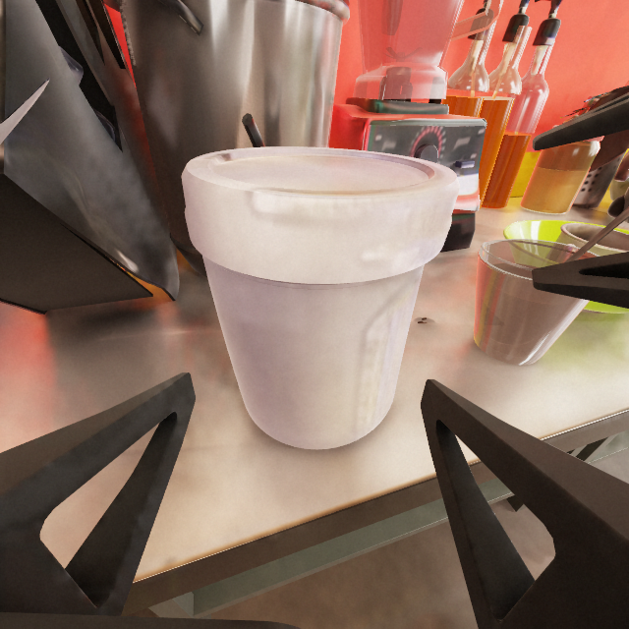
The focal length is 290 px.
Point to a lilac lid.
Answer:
(262, 229)

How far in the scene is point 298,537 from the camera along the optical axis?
0.497ft

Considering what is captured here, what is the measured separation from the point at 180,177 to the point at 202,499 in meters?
0.281

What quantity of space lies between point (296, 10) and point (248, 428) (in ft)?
1.043

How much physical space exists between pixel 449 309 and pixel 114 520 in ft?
0.987

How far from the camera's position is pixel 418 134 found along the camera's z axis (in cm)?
35.4

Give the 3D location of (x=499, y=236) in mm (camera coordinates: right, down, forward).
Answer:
(305, -129, 480)

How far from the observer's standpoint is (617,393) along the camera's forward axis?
21.2 centimetres

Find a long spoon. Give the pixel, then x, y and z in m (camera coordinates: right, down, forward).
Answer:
[601, 234], at (0.208, -0.058, 0.211)

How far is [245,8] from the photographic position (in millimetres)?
217

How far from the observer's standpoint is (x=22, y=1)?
0.144 metres

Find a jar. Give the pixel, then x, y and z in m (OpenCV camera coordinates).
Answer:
(554, 197), at (0.467, -0.228, 0.567)

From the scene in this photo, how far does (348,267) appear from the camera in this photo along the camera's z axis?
100mm

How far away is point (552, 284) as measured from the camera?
0.113 meters

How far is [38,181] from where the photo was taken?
136mm

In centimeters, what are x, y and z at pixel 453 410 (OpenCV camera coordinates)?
(4.2, 2.9, 8.9)

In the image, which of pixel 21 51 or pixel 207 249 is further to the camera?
pixel 21 51

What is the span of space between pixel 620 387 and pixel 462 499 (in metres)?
0.225

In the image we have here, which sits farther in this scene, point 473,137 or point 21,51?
point 473,137

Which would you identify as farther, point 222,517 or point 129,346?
point 129,346
